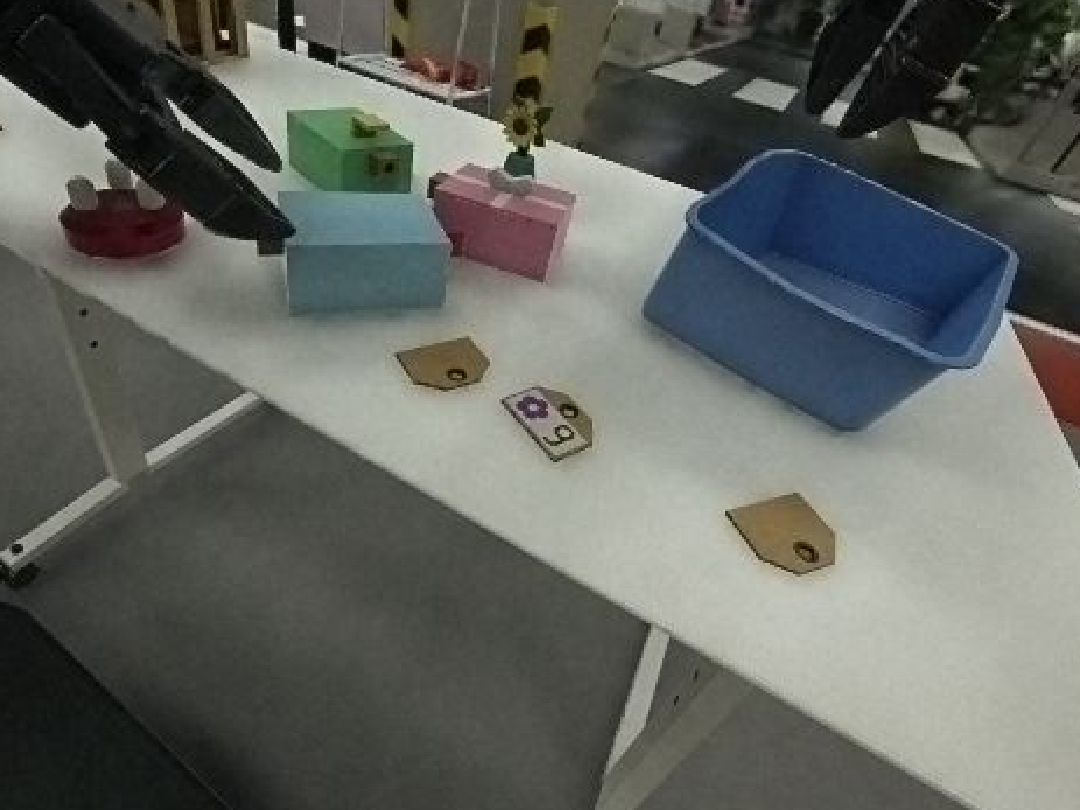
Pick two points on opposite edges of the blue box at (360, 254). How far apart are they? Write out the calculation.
True span ≈ 14.2 cm
Endpoints: (256, 254), (461, 254)
Span in pixels = 461 − 256 = 205 px
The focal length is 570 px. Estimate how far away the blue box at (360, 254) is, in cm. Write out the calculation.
Depth = focal length × true span / span in pixels = 570 × 14.2 / 205 = 39.5 cm
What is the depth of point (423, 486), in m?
0.288
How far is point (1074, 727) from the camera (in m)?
0.248
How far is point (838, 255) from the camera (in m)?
0.567
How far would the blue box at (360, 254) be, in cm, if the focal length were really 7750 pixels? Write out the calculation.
Depth = focal length × true span / span in pixels = 7750 × 14.2 / 205 = 536.8 cm
